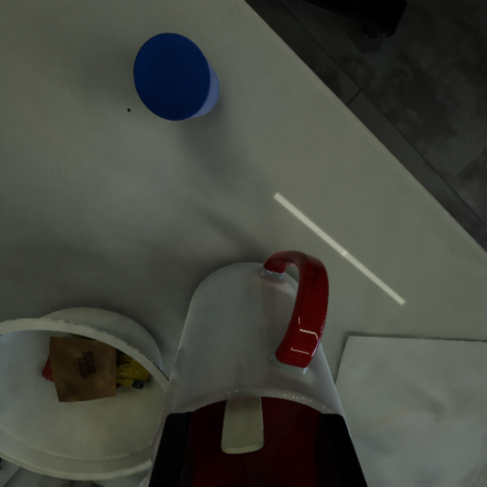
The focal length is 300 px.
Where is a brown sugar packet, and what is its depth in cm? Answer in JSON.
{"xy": [91, 376], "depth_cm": 22.6}
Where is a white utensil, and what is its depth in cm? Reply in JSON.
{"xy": [245, 422], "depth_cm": 9.9}
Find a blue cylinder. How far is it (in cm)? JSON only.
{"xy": [188, 92], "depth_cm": 11.8}
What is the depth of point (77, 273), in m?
0.219
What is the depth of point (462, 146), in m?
1.007
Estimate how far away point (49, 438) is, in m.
0.237
